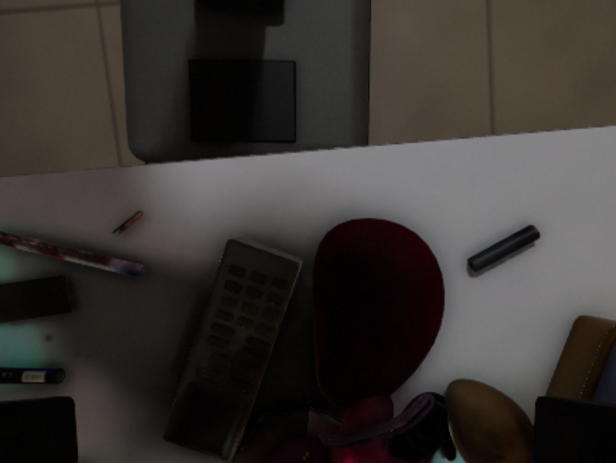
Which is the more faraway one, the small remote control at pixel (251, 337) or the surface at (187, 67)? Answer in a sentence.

Given the small remote control at pixel (251, 337) and the surface at (187, 67), the farther one from the lens is the surface at (187, 67).

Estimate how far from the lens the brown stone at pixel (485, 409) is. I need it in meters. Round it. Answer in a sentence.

The brown stone at pixel (485, 409) lies at roughly 0.22 meters from the camera.

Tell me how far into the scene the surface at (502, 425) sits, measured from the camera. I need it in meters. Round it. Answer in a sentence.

In camera coordinates, the surface at (502, 425) has a depth of 0.21 meters.

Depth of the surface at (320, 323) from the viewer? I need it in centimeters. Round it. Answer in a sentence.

From where the picture was taken, the surface at (320, 323) is about 24 centimeters away.

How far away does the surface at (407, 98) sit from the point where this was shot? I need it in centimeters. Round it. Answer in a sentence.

Seen from the camera, the surface at (407, 98) lies at a depth of 95 centimeters.

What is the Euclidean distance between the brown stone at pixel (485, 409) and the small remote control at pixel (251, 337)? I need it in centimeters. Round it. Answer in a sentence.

The straight-line distance between the brown stone at pixel (485, 409) and the small remote control at pixel (251, 337) is 14 centimeters.

